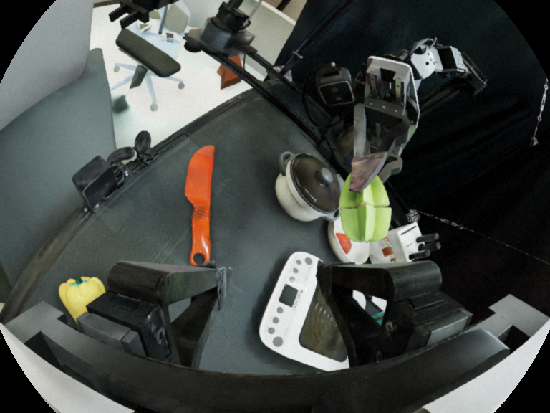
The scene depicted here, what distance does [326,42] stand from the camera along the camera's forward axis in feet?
1.542

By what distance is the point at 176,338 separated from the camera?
66 mm

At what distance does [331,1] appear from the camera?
377 millimetres

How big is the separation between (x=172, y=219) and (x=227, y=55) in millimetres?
469

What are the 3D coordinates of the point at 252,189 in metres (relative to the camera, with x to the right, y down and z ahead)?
(-0.037, -0.027, 0.335)

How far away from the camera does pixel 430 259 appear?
554 mm

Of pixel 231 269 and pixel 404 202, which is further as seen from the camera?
pixel 404 202

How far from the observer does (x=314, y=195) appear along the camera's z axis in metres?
0.310

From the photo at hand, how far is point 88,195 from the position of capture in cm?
15.4

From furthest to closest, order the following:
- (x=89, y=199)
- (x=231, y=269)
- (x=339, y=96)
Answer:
(x=339, y=96), (x=89, y=199), (x=231, y=269)

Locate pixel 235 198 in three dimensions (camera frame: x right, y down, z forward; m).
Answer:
(-0.059, -0.012, 0.310)

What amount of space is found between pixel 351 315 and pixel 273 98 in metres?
0.519

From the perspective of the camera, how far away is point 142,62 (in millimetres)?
414

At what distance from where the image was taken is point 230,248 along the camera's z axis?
0.887 feet

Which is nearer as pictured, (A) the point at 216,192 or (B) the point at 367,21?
(A) the point at 216,192

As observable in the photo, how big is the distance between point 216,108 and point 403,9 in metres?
0.580

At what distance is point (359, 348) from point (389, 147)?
0.153 meters
